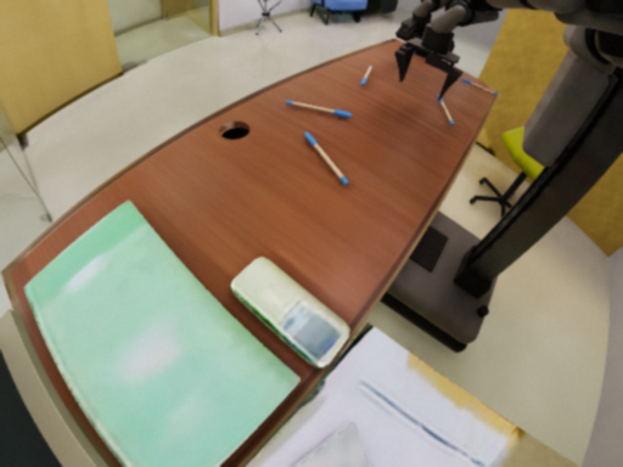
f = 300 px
Compute the depth of the green folder located at [129, 332] in camera coordinates. Round it. Answer in a sentence. Answer: From where the picture was taken, the green folder located at [129, 332] is about 29 cm away.
Compute the depth of pixel [68, 371] in camera coordinates. Round it. Answer in a sentence. Answer: From where the picture was taken, pixel [68, 371] is about 24 cm away.
Compute the depth of pixel [571, 129] in camera coordinates. Round it. Answer in a sentence. Answer: From where the picture was taken, pixel [571, 129] is about 46 cm away.
Compute the depth of pixel [521, 232] in camera coordinates. Round it. Answer in a sentence. Answer: From where the picture was taken, pixel [521, 232] is about 75 cm away.
Compute the depth of pixel [508, 156] in camera coordinates. Round it. Answer in a sentence. Answer: From where the picture was taken, pixel [508, 156] is about 180 cm away.
